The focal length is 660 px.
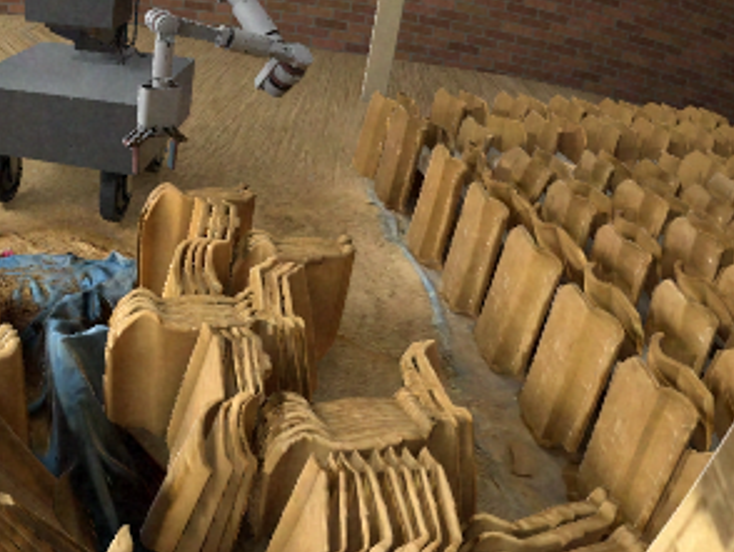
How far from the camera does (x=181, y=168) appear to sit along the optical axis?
2.177 m

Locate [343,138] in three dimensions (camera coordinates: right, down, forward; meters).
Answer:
(-0.097, -0.572, 2.713)

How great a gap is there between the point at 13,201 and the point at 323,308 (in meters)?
1.098

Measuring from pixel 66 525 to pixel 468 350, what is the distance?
1.005 m

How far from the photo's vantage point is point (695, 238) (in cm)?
156.6

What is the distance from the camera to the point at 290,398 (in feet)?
3.016

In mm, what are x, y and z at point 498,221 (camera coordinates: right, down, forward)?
(302, -124, 1496)

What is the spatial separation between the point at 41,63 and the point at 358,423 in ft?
5.005

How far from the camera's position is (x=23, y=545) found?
697 mm

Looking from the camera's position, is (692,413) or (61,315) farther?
(61,315)

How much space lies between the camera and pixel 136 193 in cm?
195.9

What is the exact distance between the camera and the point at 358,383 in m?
1.404

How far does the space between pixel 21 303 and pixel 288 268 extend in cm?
70.3

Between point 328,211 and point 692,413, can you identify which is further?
point 328,211

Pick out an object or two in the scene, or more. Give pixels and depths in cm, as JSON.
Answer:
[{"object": "stacked tiles", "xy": [6, 540], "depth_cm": 67.0}]

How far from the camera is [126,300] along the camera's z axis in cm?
103.6

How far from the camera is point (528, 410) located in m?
1.381
